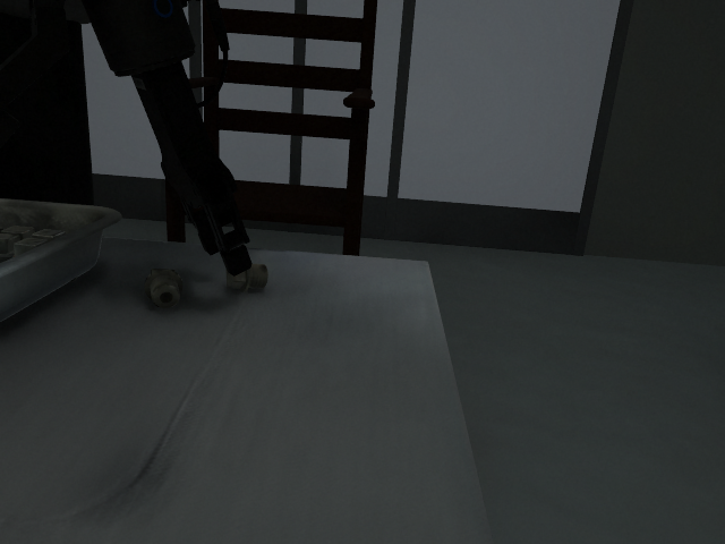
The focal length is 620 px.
The real width of the plastic plug at <168, 296> is roughly 2.7 centimetres.
Of the pair the plastic plug at <168, 296> and the wooden armchair at <331, 205>, the one farther out is the wooden armchair.
